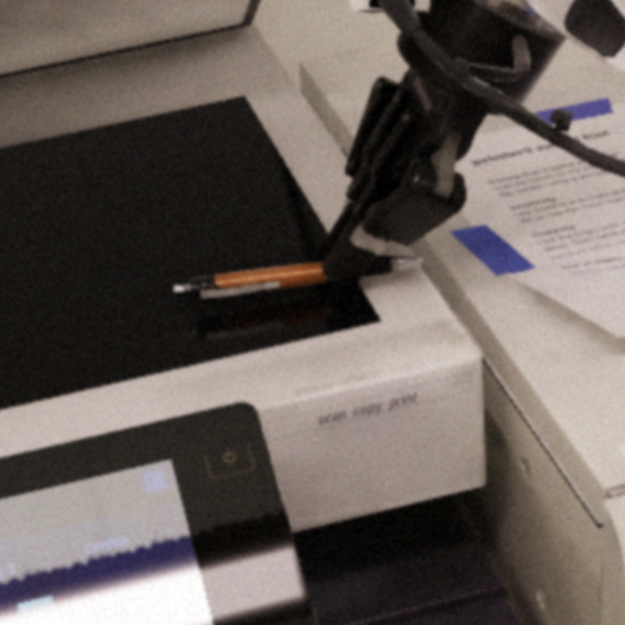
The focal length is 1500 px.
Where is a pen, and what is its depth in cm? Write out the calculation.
Location: (256, 280)
Endpoints: (174, 291), (323, 272)
Size in pixels = sqrt((323 - 174)^2 + (291 - 272)^2) = 150 px
Actual size ≈ 8.3 cm
Distance = focal length * actual size / size in pixels = 1500 * 8.3 / 150 = 83.0 cm
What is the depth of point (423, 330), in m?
0.807
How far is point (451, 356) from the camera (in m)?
0.784
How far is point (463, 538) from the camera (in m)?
0.902
